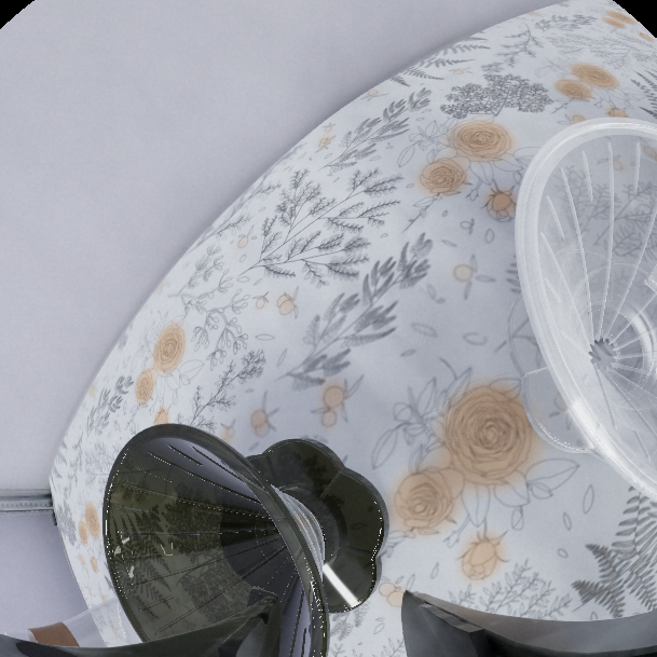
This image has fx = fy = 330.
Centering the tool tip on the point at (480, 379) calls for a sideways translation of 6.5 centimeters to the right.
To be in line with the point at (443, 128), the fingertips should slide 7.3 centimeters to the right.
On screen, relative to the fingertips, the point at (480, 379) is higher.
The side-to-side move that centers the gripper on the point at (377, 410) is 2.0 centimeters to the right.
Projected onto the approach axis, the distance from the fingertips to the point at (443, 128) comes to 13.2 centimeters.
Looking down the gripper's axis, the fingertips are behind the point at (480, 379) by 6.8 centimeters.
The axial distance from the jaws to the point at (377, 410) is 8.2 centimeters.
